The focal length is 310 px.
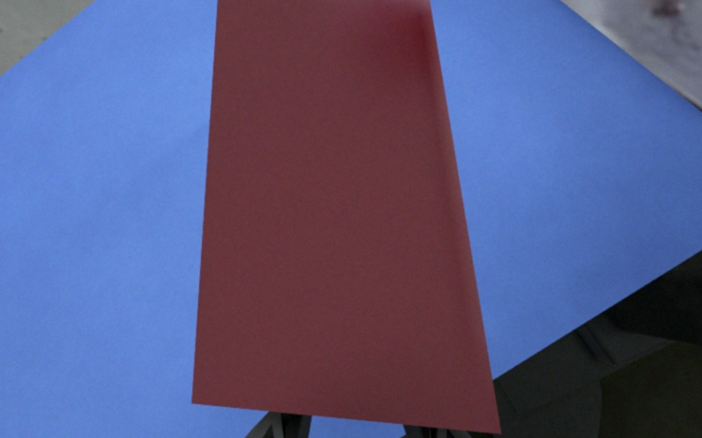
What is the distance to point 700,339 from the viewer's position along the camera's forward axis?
1.485 feet

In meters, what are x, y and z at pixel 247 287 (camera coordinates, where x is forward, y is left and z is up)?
(0.102, 0.034, -0.022)

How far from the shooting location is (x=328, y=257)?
9.8 cm

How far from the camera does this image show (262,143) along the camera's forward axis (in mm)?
113

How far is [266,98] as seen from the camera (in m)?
0.118

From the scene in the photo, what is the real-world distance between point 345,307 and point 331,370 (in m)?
0.018

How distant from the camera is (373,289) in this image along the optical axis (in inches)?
3.64

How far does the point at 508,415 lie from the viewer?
2.405 feet

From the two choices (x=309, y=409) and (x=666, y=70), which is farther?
(x=666, y=70)

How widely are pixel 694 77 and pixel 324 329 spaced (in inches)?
11.92

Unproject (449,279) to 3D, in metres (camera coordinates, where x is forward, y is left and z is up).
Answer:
(0.088, -0.028, -0.017)

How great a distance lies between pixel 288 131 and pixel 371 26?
0.049 meters

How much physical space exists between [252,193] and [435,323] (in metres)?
0.073

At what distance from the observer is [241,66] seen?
0.124m

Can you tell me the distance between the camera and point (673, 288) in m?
0.447

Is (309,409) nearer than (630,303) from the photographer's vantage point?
Yes

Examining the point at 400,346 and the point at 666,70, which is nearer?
the point at 400,346

